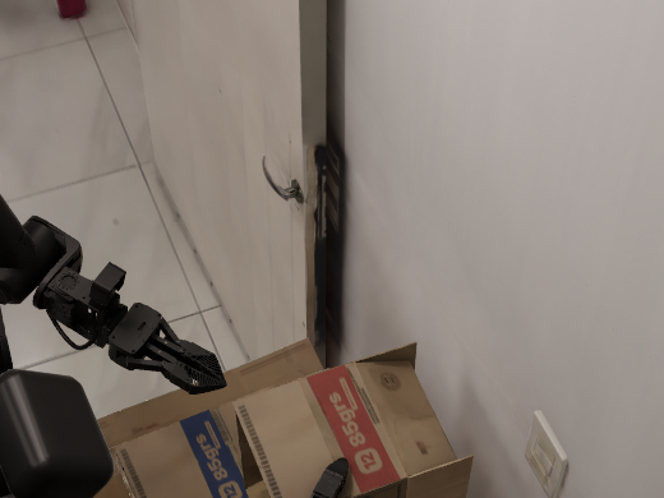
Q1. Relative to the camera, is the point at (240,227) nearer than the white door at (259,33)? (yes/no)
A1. No

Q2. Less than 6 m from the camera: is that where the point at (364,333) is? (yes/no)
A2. Yes

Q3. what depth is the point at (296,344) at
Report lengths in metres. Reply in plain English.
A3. Maybe 2.58 m.

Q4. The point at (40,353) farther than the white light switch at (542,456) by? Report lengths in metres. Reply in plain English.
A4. Something like 1.62 m.

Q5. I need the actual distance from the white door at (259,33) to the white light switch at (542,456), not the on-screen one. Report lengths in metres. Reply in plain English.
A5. Looks like 0.89 m.

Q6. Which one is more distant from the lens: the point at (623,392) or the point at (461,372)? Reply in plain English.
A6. The point at (461,372) is the farther one.

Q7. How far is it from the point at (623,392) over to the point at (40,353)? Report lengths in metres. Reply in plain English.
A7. My estimate is 2.18 m.

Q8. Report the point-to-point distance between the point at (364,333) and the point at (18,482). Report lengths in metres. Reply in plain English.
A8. My estimate is 1.18 m.

